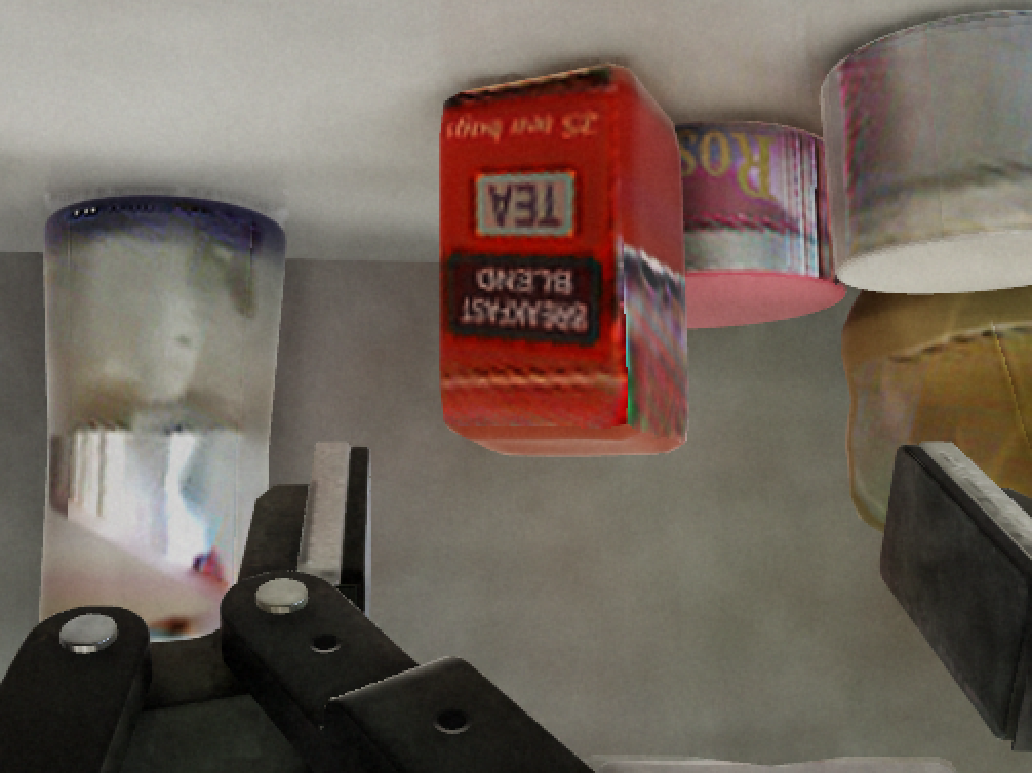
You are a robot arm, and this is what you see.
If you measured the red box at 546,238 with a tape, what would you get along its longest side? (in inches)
2.8 inches
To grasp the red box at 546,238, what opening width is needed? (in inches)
1.9 inches
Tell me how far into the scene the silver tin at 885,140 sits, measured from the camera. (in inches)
7.8 inches
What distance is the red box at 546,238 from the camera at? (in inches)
8.3 inches
